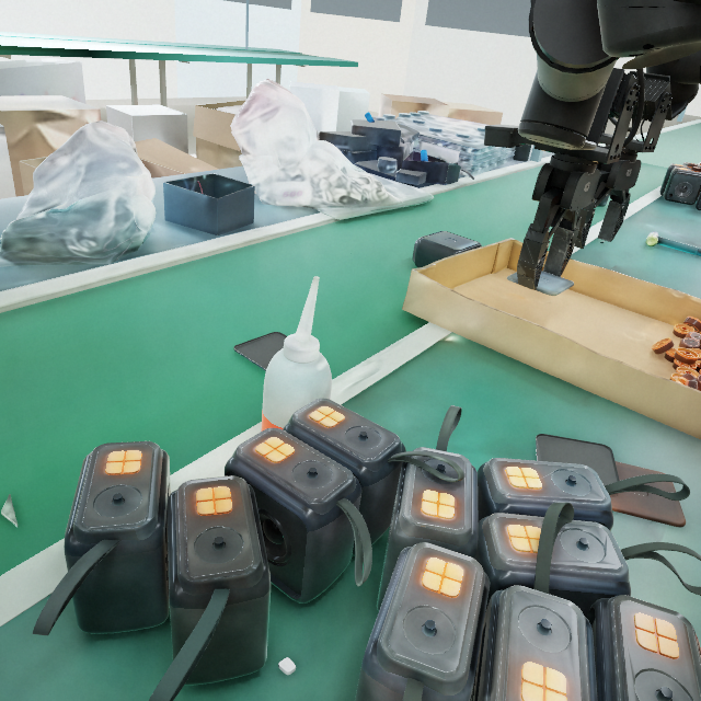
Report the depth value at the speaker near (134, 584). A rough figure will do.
35 centimeters.
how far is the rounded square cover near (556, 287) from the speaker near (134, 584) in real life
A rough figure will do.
66 centimeters.
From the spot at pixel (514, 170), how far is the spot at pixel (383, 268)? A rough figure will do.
108 centimeters.
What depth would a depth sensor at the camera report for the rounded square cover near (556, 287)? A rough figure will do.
80 centimeters.
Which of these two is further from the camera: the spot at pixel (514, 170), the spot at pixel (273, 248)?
The spot at pixel (514, 170).
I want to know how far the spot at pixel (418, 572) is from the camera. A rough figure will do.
32 centimeters.
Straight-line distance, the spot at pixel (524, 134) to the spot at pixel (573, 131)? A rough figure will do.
5 centimeters.
